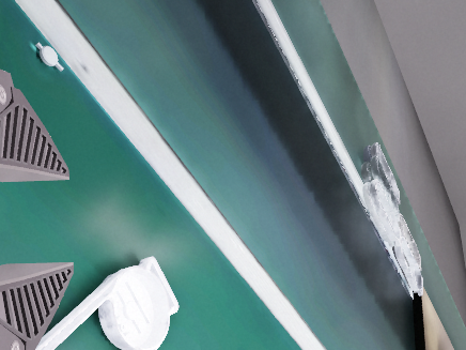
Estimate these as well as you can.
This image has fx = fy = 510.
The point at (104,137) lies roughly 227 millimeters from the fingertips.
In the tool frame, the up-or-down offset from the tool line to the point at (59,309) is 60 millimeters down.
Seen from the camera, the point at (159,59) lies at a depth of 516 millimeters.
Along the tool axis, the point at (59,309) sits beyond the tool tip by 129 millimeters.
For the arm to point straight at the point at (159,59), its up/down shift in the gripper's own frame is 157 millimeters up.
